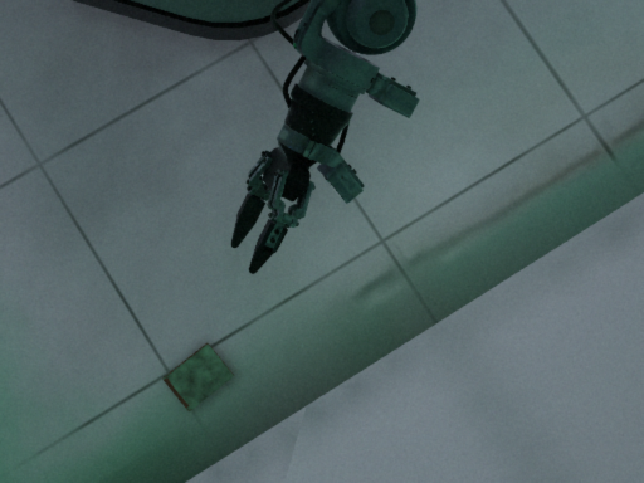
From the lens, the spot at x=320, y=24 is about 1.54 m away.
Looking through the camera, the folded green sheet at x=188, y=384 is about 1.76 m away.
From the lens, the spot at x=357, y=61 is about 1.54 m away.
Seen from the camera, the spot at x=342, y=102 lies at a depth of 1.56 m.
